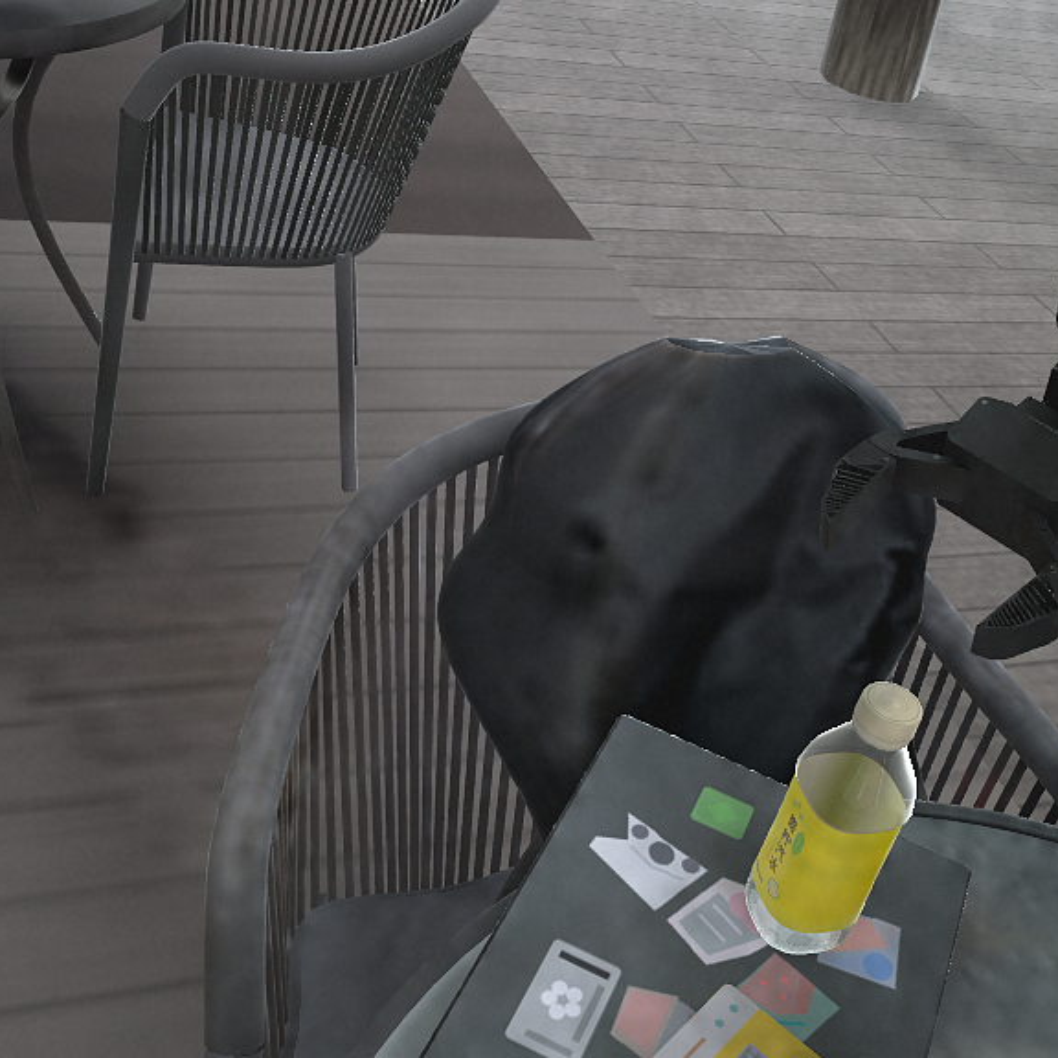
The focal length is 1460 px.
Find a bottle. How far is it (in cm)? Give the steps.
Position in the image: (818, 902)
Edges: (777, 816), (881, 868)
Size in the image = √((881 - 777)² + (868 - 816)²) = 116 px
Real size ≈ 5.9 cm
Distance = focal length · real size / size in the image = 1460 · 5.9 / 116 = 74.3 cm
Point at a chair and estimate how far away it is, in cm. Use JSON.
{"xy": [309, 974], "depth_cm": 112.3}
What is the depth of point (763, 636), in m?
1.033
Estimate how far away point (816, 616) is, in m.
1.045
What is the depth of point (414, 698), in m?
1.163
